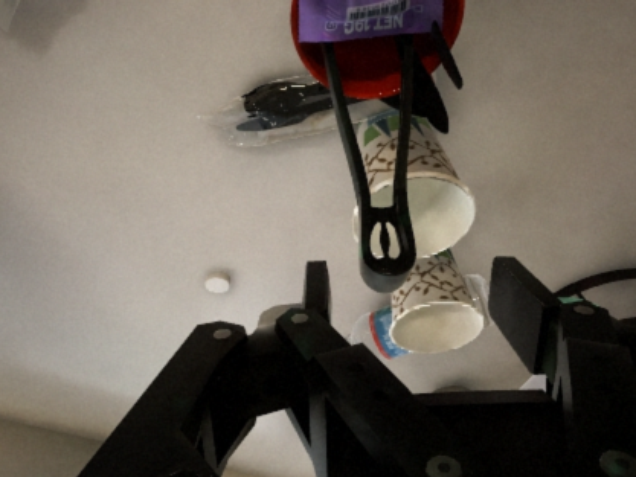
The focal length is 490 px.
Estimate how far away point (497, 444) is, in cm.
8.6
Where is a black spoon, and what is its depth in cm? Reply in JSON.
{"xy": [440, 121], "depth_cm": 25.2}
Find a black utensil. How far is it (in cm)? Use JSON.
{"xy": [435, 34], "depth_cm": 24.7}
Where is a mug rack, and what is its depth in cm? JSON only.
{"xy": [598, 278], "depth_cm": 58.5}
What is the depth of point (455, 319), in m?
0.50
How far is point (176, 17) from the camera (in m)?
0.35
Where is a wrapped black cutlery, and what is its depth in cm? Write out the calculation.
Position in the image: (264, 105)
Edges: (260, 85), (273, 143)
Size in the image = √((273 − 260)² + (143 − 85)²) = 59 px
True size ≈ 4.8 cm
Distance = focal length × true size / size in the image = 490 × 4.8 / 59 = 39.9 cm
